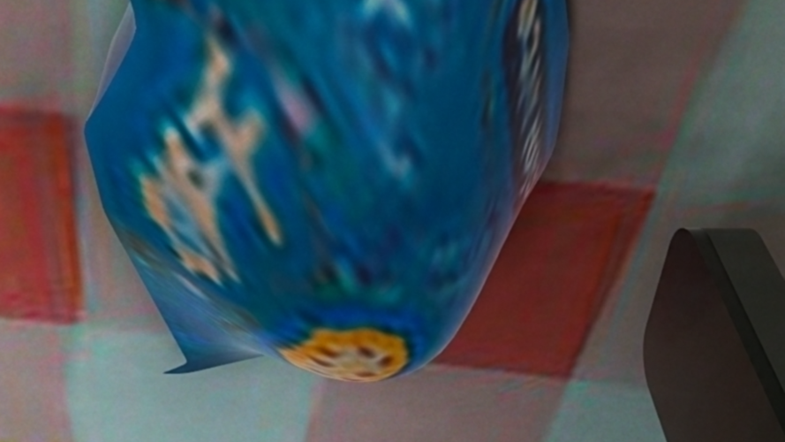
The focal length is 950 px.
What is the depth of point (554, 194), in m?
0.139
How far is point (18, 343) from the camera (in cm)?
15.9
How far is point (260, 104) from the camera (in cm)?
10.1
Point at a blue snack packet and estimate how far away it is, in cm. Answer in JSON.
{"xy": [353, 194], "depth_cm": 10.3}
